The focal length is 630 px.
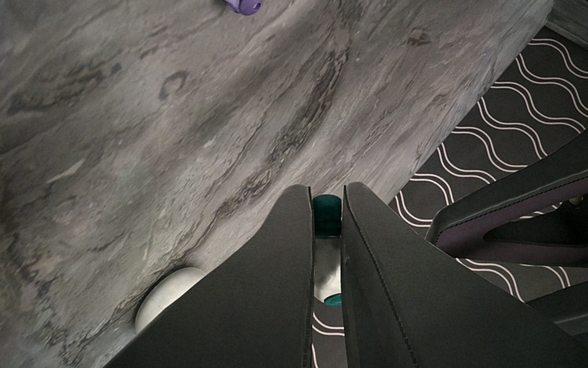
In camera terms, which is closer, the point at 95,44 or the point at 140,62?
the point at 95,44

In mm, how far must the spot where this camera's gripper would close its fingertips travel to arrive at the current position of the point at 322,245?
8

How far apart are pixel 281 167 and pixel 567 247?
212 millimetres

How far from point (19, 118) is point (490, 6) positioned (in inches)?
17.06

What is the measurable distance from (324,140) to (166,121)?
0.560 ft

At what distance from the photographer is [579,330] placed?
0.141m

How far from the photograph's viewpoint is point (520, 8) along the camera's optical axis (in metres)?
0.612

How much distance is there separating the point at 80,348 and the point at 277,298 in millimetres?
272

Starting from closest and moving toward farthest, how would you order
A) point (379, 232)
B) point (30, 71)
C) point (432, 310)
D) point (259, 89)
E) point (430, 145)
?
point (432, 310) → point (379, 232) → point (30, 71) → point (259, 89) → point (430, 145)

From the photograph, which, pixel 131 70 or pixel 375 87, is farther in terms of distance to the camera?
pixel 375 87

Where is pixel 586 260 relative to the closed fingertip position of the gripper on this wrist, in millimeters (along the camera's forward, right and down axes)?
(66, 85, 19)

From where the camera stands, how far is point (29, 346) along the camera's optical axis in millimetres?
274

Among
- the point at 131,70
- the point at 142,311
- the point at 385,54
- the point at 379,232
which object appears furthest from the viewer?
the point at 385,54

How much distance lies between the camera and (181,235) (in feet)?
1.070

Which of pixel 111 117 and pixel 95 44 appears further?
pixel 111 117

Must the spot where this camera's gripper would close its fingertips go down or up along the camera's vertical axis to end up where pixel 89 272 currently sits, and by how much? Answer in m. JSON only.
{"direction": "down", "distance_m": 0.034}

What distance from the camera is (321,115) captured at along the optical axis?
14.84 inches

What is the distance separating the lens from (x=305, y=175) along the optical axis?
420mm

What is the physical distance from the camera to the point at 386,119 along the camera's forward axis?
488 mm

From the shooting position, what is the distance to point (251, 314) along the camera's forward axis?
69 mm

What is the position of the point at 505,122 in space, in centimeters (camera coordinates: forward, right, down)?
(76.7, 25.9, -7.6)

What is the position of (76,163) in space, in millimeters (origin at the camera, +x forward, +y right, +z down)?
(222, -77, -7)

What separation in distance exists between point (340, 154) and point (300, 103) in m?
0.115

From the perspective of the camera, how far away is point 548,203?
16.4cm

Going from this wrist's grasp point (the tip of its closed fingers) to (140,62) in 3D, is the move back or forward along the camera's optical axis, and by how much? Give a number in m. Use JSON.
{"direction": "forward", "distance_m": 0.086}

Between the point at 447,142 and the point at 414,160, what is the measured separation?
12.2 centimetres

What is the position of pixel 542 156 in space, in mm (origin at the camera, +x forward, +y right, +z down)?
(748, 297, -33)
